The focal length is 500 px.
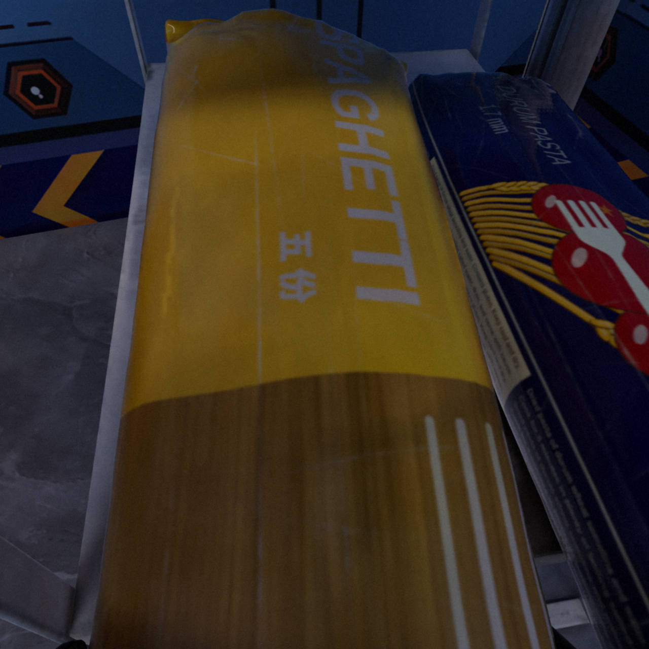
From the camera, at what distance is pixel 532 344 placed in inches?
5.08

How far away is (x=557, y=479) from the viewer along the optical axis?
0.372 ft

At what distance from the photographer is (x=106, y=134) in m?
0.426

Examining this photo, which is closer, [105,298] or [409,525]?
[409,525]

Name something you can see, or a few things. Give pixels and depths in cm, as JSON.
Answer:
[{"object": "yellow pasta bag", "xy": [361, 420], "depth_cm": 8.7}]

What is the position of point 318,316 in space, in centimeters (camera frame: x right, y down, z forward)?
(-0.1, -0.2, 9.9)

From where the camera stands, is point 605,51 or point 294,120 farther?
point 605,51

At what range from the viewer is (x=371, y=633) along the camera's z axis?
69 millimetres

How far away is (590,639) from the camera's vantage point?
0.256 metres

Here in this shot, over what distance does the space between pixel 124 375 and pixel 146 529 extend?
83mm

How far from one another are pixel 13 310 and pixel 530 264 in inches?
15.35

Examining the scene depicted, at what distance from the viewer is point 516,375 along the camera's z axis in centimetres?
13.0

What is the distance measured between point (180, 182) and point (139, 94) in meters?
0.341

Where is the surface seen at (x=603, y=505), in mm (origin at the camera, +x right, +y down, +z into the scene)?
(57, 37, 104)

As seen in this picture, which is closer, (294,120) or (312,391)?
(312,391)

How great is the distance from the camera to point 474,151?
0.178m

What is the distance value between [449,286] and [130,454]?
0.074m

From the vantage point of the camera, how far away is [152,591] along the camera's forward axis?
0.079m
